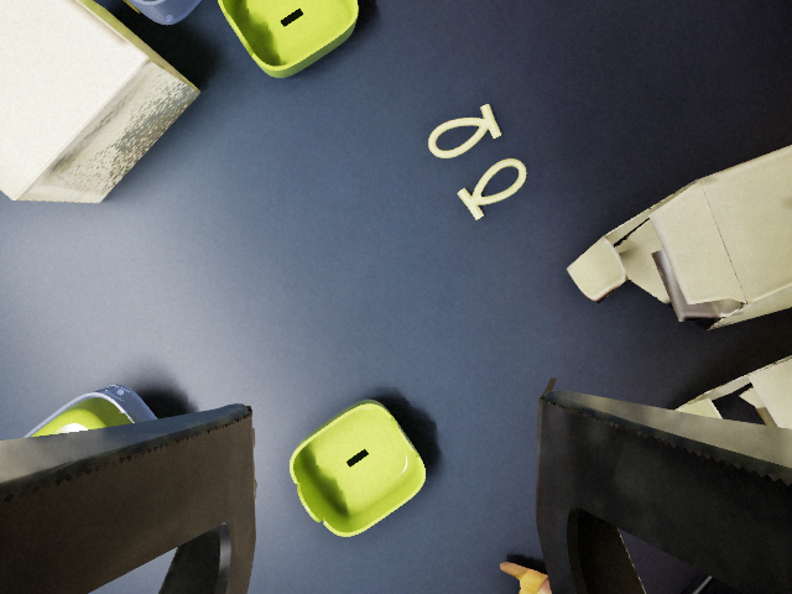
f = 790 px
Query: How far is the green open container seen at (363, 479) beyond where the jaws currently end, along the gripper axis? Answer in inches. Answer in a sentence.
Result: The remaining forward travel before the fingers are even with the green open container seen at (363, 479) is 8 inches.
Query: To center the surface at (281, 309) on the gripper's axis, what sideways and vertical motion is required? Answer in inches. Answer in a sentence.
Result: To line the gripper up with the surface at (281, 309) in its own frame, it should move 2 inches to the left and 2 inches down.
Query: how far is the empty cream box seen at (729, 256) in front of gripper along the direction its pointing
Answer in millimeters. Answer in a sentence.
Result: Only counting the approach direction, the empty cream box seen at (729, 256) is forward of the fingertip plane by 180 millimeters.
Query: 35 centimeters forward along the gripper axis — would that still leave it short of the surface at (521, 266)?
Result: no
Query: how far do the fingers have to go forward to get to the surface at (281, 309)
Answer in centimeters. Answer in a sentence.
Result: Depth-wise, along the approach, the surface at (281, 309) lies in front of the fingers by 22 centimeters.
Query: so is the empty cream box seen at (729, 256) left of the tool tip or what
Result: no
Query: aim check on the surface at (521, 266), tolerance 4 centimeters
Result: no
